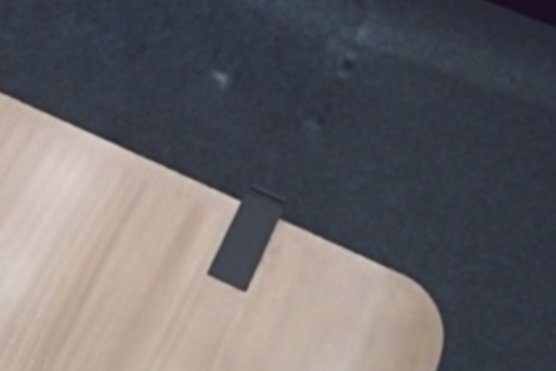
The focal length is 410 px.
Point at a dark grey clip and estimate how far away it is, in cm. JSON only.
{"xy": [233, 264], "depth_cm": 19.9}
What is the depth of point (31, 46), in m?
0.88
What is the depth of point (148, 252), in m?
0.20
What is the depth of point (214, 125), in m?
0.86
